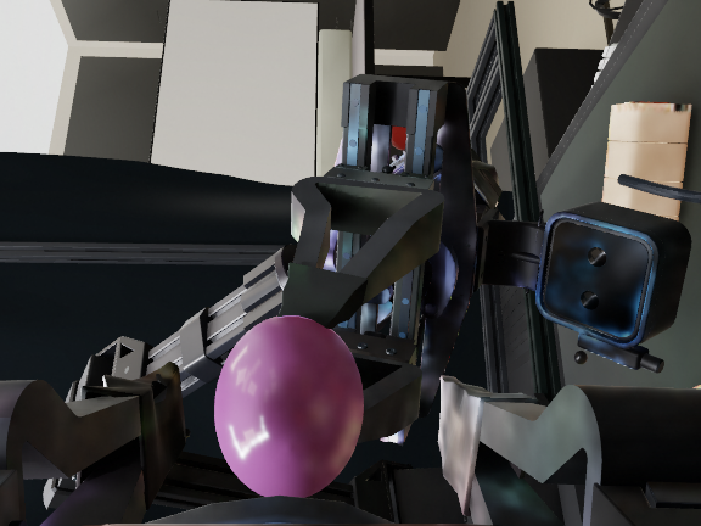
<question>Which one is closer to the fingertips here, the spot at (348, 244) or the purple egg-shaped toy?</question>
<answer>The purple egg-shaped toy</answer>
<question>pointing line of jaws within 1 cm of the spot at (273, 473)</question>
<answer>No</answer>
<question>Please estimate how far the spot at (273, 473) lies ahead of the gripper tips along its pointing axis. Measure in centimetres.</question>
<answer>0.7 cm</answer>
